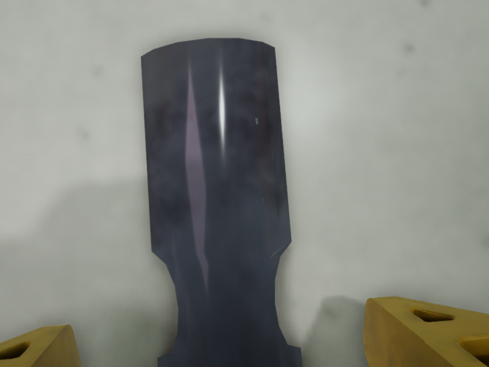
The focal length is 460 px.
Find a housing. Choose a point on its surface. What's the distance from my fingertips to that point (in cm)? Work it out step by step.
Where the fingertips would meet: at (220, 333), depth ≈ 9.2 cm
Housing: at (226, 308), depth ≈ 9.6 cm
Forward = object depth - fingertip depth = 9.6 - 9.2 = 0.4 cm
Right of the fingertips ≈ 0.1 cm
Down from the fingertips ≈ -0.3 cm
Distance = √(forward² + right² + down²) = √(0.4² + 0.1² + (-0.3)²) = 0.5 cm
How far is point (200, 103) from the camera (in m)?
0.101
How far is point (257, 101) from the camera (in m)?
0.104
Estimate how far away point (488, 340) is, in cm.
6.8
